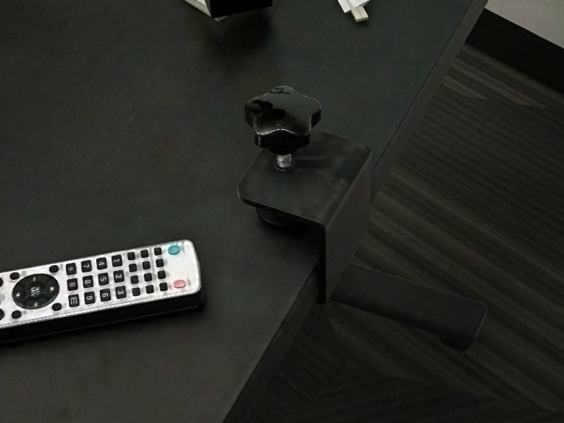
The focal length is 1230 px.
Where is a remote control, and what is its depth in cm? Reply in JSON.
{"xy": [48, 306], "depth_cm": 76.5}
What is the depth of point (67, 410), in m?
0.736
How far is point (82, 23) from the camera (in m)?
1.004
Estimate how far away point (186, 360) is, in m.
0.757
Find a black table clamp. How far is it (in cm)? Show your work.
Position in the image: (329, 198)
Edge pixels: (260, 221), (365, 144)
Apparent size = sqrt((365 - 260)^2 + (221 - 144)^2) = 130 px
Actual size ≈ 8.7 cm
Distance = focal length * actual size / apparent size = 1230 * 8.7 / 130 = 82.3 cm
